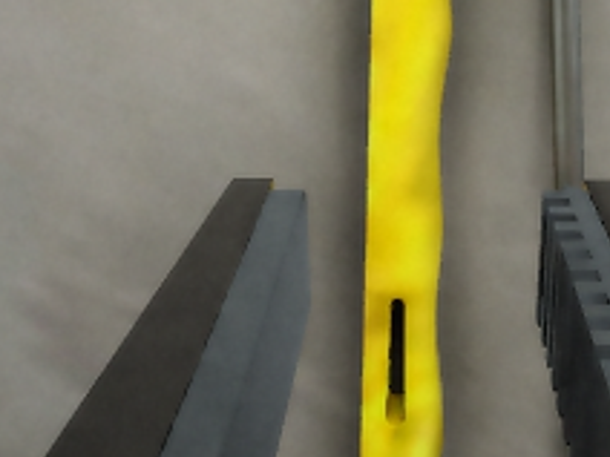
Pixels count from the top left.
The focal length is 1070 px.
* **shallower of the thin metal rod at pixel column 565, row 93 and the point at column 171, row 306:** the point at column 171, row 306
* **the point at column 1, row 113 ↔ the thin metal rod at pixel column 565, row 93 distance:** 7.1 centimetres
* **range the point at column 171, row 306 to the point at column 4, row 102:** 7.9 centimetres
* **the point at column 1, row 113 observed depth:** 14.2 centimetres
* **the point at column 280, row 81 distance from lens:** 13.6 centimetres
* **the point at column 4, row 102 camera range:** 14.1 centimetres
* **the point at column 597, row 349 depth estimate:** 6.3 centimetres
